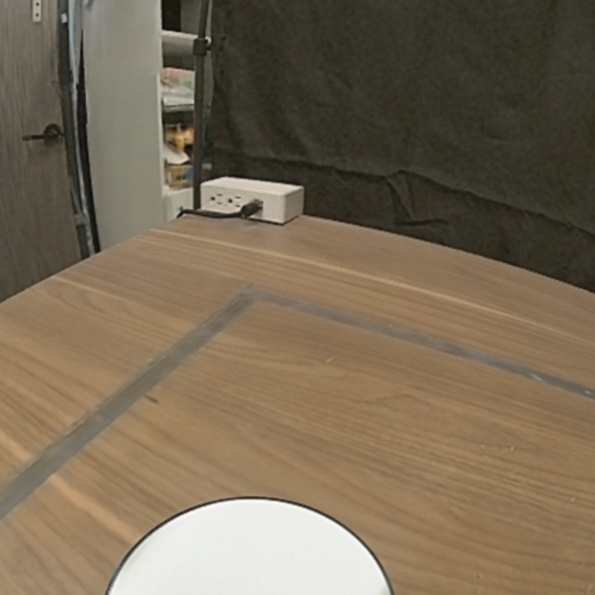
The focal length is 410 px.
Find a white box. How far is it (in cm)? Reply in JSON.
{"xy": [265, 196], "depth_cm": 53.7}
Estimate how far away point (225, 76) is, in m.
0.603
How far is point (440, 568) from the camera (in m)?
0.157
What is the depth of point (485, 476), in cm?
19.9
